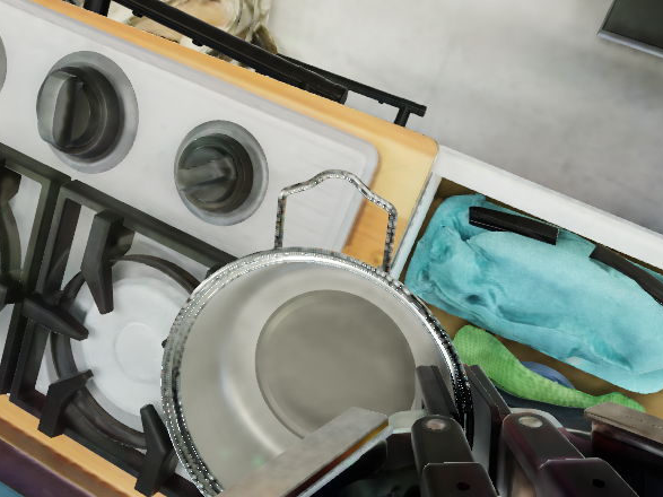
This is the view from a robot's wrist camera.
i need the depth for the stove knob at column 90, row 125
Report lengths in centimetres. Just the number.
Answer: 24.8
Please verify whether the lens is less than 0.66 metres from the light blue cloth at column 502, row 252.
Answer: Yep
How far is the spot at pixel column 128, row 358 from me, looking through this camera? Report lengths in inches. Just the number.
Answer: 10.8
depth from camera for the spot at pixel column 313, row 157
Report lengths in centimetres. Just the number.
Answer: 23.2
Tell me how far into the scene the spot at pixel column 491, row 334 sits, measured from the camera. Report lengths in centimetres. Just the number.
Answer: 32.5
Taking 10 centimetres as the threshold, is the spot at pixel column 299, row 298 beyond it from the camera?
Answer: Yep
